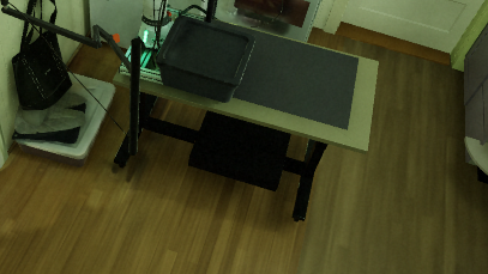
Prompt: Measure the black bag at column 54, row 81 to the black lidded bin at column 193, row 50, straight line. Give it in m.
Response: 0.98 m

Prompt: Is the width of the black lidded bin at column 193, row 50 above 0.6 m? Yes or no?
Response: no

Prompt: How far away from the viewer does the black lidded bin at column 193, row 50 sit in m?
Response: 2.52 m

